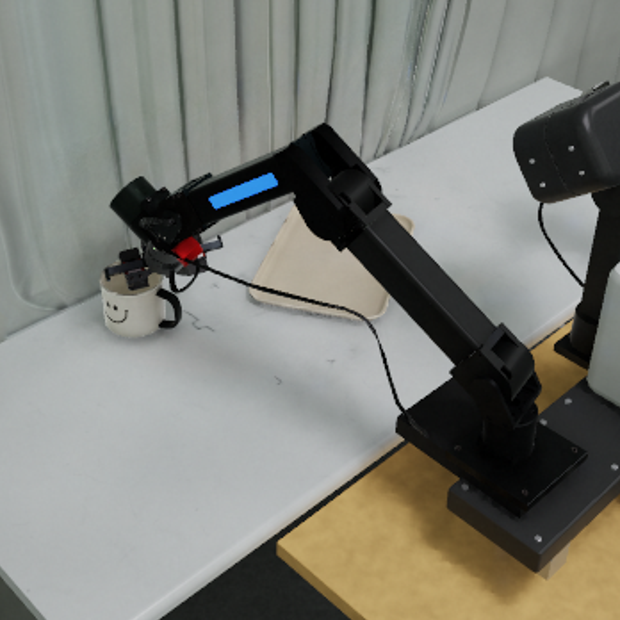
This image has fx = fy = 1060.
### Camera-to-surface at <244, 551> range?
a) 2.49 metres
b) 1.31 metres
b)

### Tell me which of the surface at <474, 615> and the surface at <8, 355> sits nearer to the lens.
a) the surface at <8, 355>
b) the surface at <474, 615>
b)

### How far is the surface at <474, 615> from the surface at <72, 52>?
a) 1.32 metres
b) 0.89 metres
b)

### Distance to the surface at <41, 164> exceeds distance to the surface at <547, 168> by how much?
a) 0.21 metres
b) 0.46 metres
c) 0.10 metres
a)

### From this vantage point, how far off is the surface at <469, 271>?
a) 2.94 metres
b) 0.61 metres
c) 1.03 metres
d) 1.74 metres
d)

